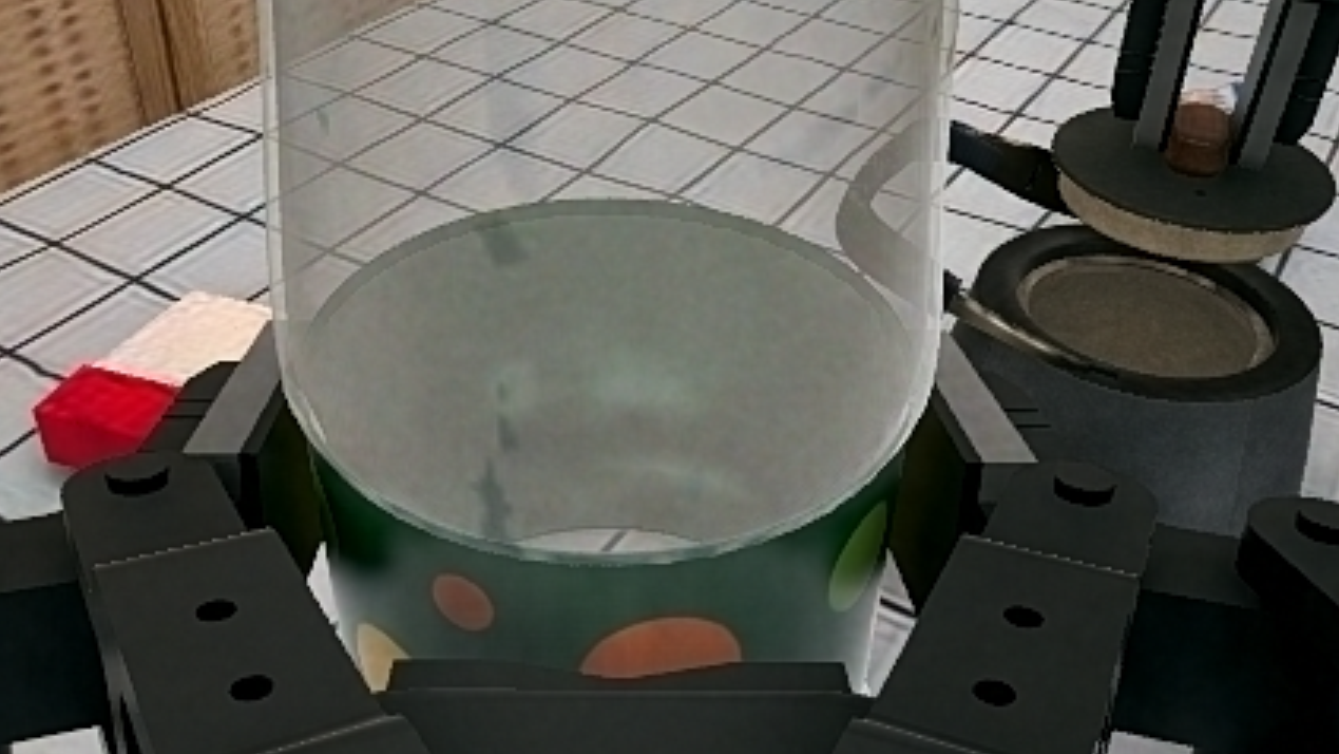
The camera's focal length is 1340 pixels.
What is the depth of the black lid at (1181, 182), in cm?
27.8
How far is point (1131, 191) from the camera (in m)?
0.282
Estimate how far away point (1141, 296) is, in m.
0.361
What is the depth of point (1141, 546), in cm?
10.4
